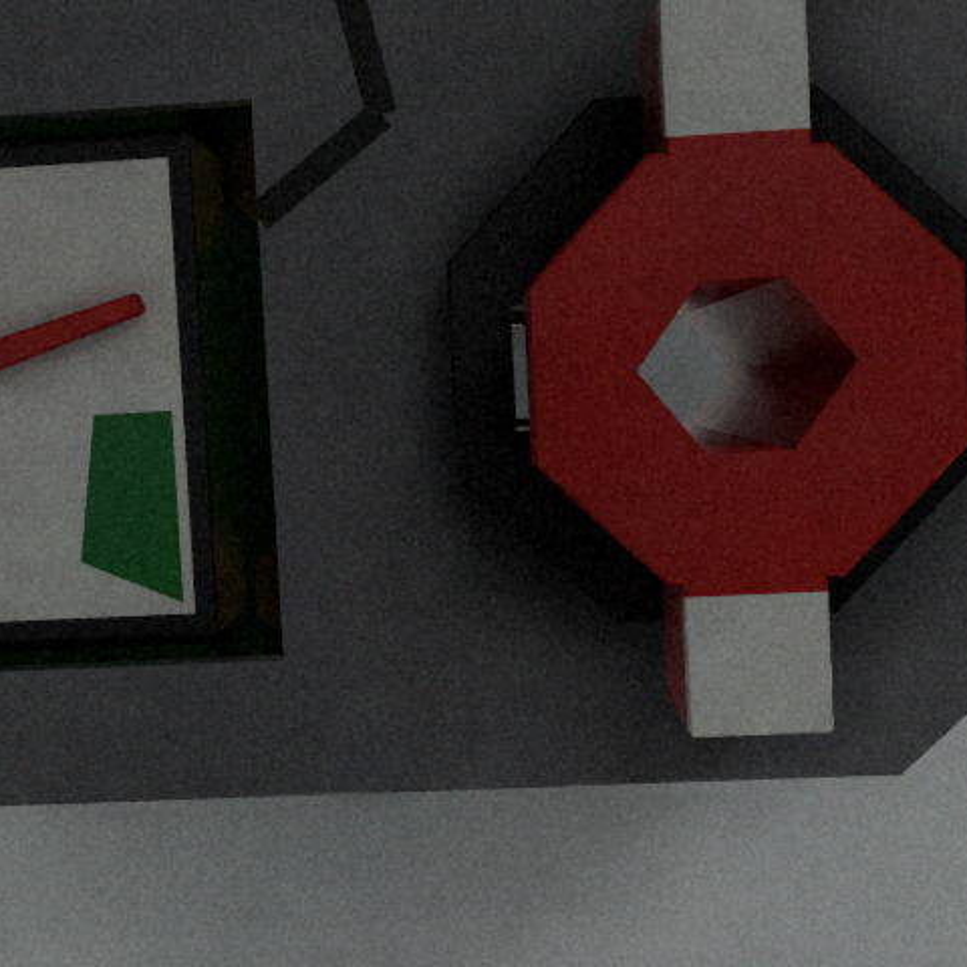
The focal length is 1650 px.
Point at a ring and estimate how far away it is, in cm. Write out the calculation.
Location: (829, 244)
Endpoints: (527, 374), (966, 359)
Size in the image = sqrt((966 - 527)^2 + (374 - 359)^2) = 439 px
True size ≈ 3.0 cm
Distance from the camera = focal length * true size / size in the image = 1650 * 3.0 / 439 = 11.3 cm
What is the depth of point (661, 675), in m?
0.14
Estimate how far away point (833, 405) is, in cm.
11.4
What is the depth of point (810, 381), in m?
0.13
